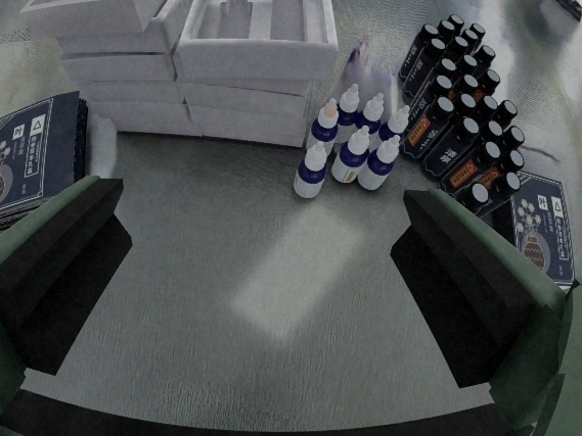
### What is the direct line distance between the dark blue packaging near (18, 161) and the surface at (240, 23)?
About 0.347 metres apart.

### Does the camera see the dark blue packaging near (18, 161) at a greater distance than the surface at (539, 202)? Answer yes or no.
No.

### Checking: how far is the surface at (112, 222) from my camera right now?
The depth is 0.082 metres.

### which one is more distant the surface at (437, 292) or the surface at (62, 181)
The surface at (62, 181) sits farther back.

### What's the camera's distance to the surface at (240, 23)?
Maybe 0.291 metres.

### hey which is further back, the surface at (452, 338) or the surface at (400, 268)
The surface at (400, 268) is the farther one.

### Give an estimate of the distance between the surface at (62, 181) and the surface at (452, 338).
I get 0.428 metres.

